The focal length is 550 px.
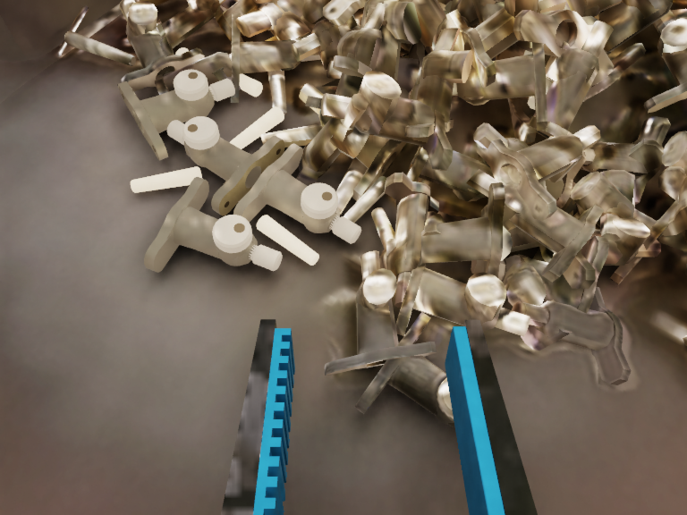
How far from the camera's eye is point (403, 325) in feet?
0.573

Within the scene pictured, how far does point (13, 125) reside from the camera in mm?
221

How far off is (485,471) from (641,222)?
0.439ft

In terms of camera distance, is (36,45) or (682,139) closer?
(682,139)

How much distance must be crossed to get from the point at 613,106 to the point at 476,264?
0.092 m

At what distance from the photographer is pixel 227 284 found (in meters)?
0.194

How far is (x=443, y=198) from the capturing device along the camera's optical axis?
0.707 ft

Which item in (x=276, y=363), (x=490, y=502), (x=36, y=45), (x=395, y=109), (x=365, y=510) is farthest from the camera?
(x=36, y=45)

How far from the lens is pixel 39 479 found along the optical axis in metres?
0.161

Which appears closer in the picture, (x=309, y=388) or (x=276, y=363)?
(x=276, y=363)

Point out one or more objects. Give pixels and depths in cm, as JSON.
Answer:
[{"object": "off-white rod", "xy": [140, 185], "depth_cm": 20.5}, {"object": "flanged fitting", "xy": [419, 384], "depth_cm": 16.8}]

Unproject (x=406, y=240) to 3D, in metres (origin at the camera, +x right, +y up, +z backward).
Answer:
(0.021, 0.006, -0.184)

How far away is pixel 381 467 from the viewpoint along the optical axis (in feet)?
0.553

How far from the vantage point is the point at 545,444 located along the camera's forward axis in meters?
0.175

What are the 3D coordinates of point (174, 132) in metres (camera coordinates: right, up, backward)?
(-0.065, 0.048, -0.212)

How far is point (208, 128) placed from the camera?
203mm

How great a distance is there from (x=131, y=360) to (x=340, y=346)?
6.9 cm

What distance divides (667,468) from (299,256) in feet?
0.454
